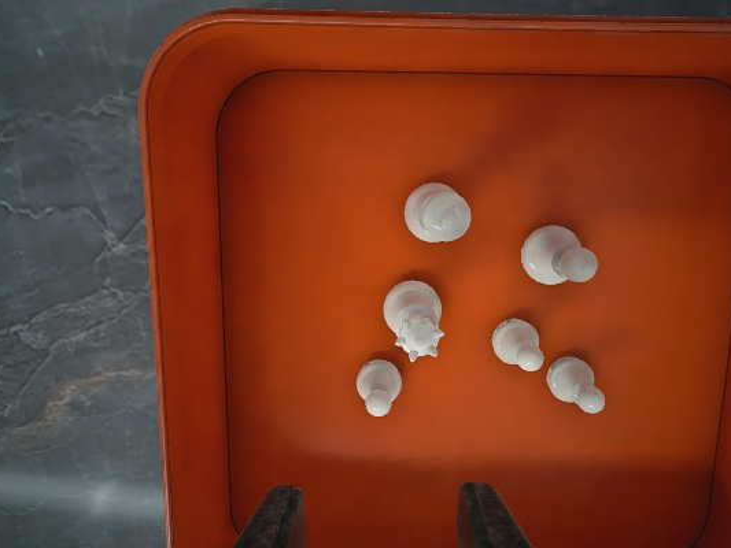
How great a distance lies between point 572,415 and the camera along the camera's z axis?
0.583ft

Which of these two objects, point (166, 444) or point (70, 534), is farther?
point (70, 534)

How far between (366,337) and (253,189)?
0.214 ft

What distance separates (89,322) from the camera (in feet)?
0.603

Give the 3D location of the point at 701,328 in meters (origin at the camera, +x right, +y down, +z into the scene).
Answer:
(0.121, 0.019, 0.171)

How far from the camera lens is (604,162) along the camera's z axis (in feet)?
0.535

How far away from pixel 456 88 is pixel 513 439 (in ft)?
0.418

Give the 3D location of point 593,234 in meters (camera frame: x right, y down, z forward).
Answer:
(0.079, -0.014, 0.167)

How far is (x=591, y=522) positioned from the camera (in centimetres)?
18.4

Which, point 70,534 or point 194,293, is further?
point 70,534

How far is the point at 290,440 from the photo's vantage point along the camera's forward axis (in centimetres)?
18.3

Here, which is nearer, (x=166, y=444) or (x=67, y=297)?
(x=166, y=444)

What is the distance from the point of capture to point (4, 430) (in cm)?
19.2

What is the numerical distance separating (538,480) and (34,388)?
0.192 m

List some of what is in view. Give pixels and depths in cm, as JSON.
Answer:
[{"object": "white chess pawn", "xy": [580, 387], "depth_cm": 15.9}]

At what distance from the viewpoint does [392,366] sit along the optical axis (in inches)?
6.80

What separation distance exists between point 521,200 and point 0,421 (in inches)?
8.25

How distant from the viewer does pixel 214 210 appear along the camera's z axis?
0.167 m
